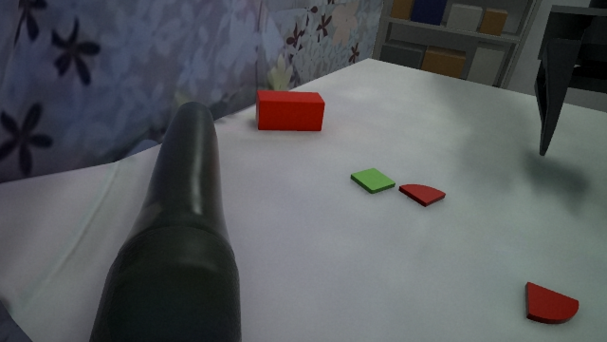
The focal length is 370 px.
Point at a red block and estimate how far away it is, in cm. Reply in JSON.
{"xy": [298, 110], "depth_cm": 34.0}
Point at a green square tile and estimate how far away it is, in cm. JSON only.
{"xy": [371, 180], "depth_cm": 27.9}
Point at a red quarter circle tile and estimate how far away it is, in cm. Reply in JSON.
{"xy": [549, 309], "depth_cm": 18.8}
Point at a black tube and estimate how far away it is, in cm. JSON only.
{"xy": [182, 196], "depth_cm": 16.8}
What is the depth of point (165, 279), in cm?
11.9
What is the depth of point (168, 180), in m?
0.183
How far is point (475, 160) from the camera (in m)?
0.341
